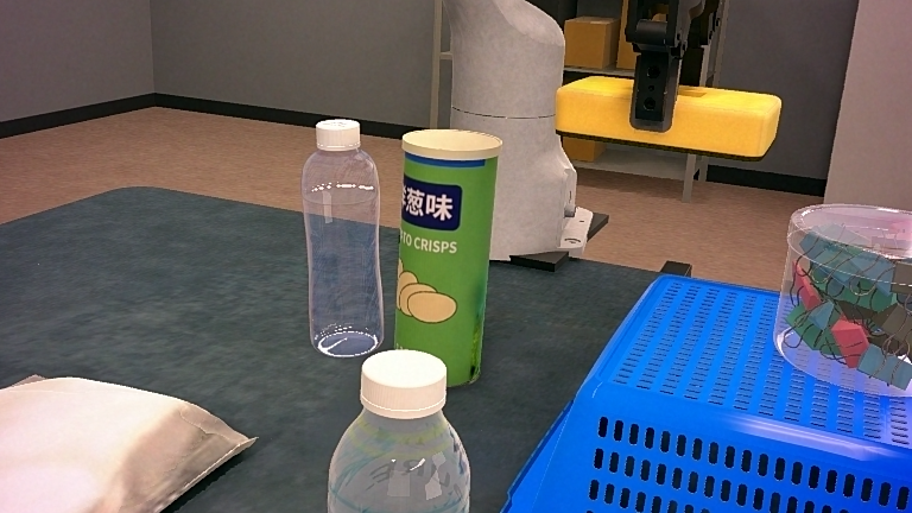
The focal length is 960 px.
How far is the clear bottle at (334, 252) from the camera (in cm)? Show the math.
Actual span ~ 5.2 cm
Endpoints: (307, 253), (378, 251)
Span in pixels = sqrt((378 - 307)**2 + (253 - 251)**2) = 71 px
Distance = focal length * actual span / span in pixels = 960 * 5.2 / 71 = 70.3 cm
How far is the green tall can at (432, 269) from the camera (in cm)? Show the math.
Actual span ~ 6.4 cm
Endpoints: (398, 268), (487, 273)
Span in pixels = sqrt((487 - 398)**2 + (273 - 268)**2) = 89 px
Distance = focal length * actual span / span in pixels = 960 * 6.4 / 89 = 69.0 cm
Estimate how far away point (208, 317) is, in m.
0.793
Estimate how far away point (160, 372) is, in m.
0.693
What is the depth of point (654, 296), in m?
0.605
